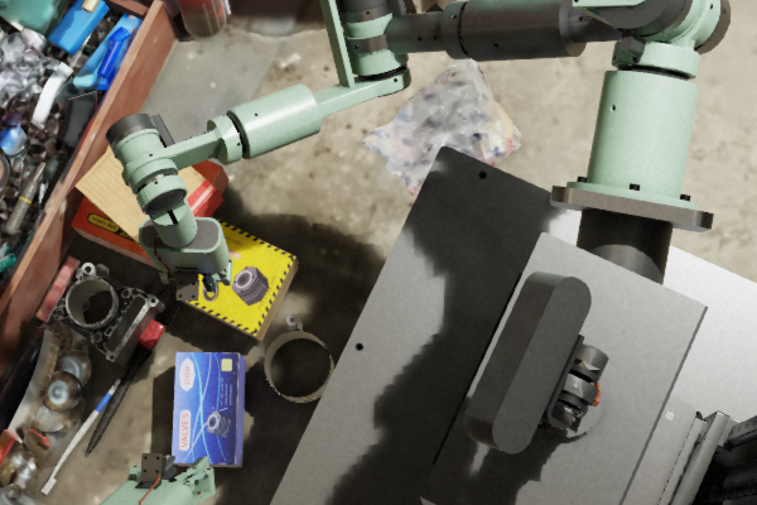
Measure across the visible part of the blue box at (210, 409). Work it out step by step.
Physical size ≈ 9.8 cm
Edges: (172, 408), (243, 410)
Apparent size = √((243 - 172)² + (410 - 408)²) = 71 px
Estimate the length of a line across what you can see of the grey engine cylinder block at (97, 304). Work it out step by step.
Physical size ≈ 12.2 cm
Edges: (72, 286), (141, 335)
Apparent size = √((141 - 72)² + (335 - 286)²) = 85 px
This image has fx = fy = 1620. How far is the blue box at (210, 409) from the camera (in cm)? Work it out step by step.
Depth = focal length × physical size / apparent size = 1620 × 9.8 / 71 = 223.6 cm
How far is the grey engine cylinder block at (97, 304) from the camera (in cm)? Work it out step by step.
Depth = focal length × physical size / apparent size = 1620 × 12.2 / 85 = 232.5 cm
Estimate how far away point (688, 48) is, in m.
1.588
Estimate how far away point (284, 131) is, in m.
1.836
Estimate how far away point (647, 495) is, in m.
1.666
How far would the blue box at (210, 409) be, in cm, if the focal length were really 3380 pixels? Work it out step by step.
Depth = focal length × physical size / apparent size = 3380 × 9.8 / 71 = 466.5 cm
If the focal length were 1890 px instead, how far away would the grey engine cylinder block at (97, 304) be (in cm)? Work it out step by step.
Depth = focal length × physical size / apparent size = 1890 × 12.2 / 85 = 271.3 cm
